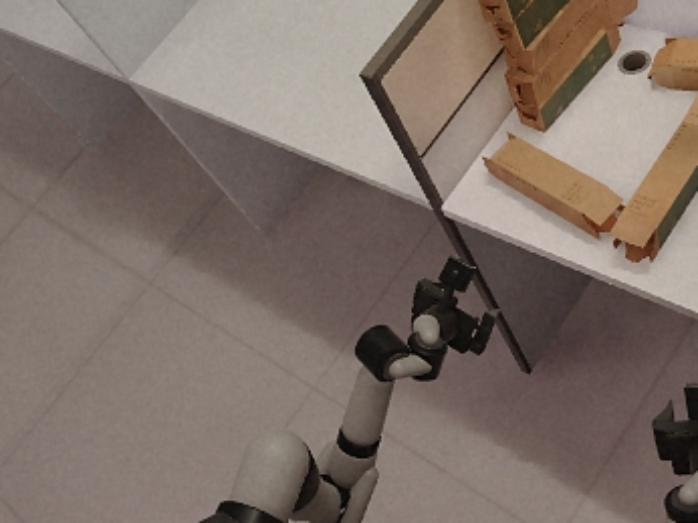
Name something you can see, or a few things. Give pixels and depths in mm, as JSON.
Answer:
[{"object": "stacked carton", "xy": [569, 53], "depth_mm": 1466}]

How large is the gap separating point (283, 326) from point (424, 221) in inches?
20.71

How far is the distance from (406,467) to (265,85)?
0.994 metres

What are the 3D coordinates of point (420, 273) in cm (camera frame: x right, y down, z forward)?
(20.8, 3.6, 238.6)

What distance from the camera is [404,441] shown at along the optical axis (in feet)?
6.968

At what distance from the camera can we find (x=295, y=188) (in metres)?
2.721

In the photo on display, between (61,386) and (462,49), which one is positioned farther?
(61,386)

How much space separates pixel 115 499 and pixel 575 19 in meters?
1.808

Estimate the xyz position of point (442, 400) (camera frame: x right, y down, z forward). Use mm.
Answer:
(245, 364, 2141)

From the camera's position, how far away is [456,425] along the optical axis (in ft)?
6.852

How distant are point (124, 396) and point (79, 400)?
0.172 metres

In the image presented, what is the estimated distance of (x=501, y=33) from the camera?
1.373 m

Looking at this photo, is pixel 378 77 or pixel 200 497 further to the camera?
pixel 200 497

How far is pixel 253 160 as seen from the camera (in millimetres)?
2545

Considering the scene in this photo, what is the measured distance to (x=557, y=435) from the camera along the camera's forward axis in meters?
1.968

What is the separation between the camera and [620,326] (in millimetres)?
2052

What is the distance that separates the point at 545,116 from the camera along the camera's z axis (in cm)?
149.1

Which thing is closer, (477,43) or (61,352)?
(477,43)
